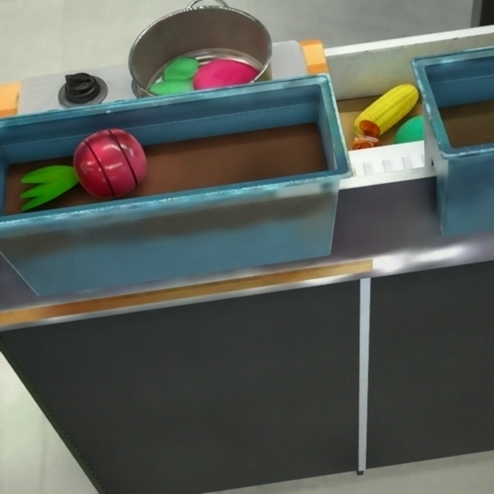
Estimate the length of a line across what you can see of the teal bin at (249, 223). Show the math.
Real size ~ 14.1 cm
Edge pixels: (159, 95), (184, 275)
Apparent size = sqrt((184 - 159)**2 + (275 - 95)**2) = 182 px
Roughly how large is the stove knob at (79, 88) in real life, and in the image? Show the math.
Real size ~ 3.6 cm
Edge pixels: (64, 88), (101, 88)
Apparent size = 101 - 64 = 37 px
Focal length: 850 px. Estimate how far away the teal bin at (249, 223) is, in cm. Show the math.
Depth = focal length * real size / apparent size = 850 * 14.1 / 182 = 65.9 cm
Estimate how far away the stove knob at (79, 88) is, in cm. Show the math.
Depth = focal length * real size / apparent size = 850 * 3.6 / 37 = 82.7 cm
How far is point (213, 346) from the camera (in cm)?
83.7
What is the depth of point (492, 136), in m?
0.637
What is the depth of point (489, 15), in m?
1.296
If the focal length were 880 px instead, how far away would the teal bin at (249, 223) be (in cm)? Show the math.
Depth = focal length * real size / apparent size = 880 * 14.1 / 182 = 68.2 cm
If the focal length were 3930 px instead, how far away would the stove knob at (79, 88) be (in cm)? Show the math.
Depth = focal length * real size / apparent size = 3930 * 3.6 / 37 = 382.4 cm
